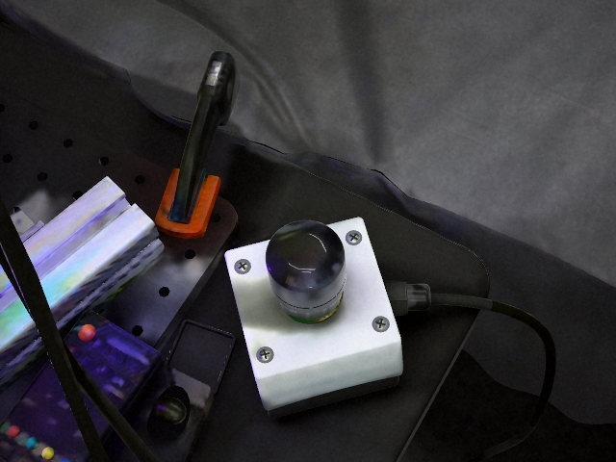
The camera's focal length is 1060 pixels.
[request] quick q: the emergency stop box @ 327,297 farther from cam than the spot at pixel 163,87? True or false?
[reply] false
[request] Need the farther of the spot at pixel 170,386 and the spot at pixel 356,115 from the camera.
[reply] Probably the spot at pixel 356,115.
[request] What's the camera depth reading for the spot at pixel 442,305 (centimetres)?
[reply] I'd estimate 57.2 centimeters.
[request] Between the spot at pixel 280,22 and the emergency stop box @ 327,297, what's the distance (centimetres)?
[reply] 24.5 centimeters or so.
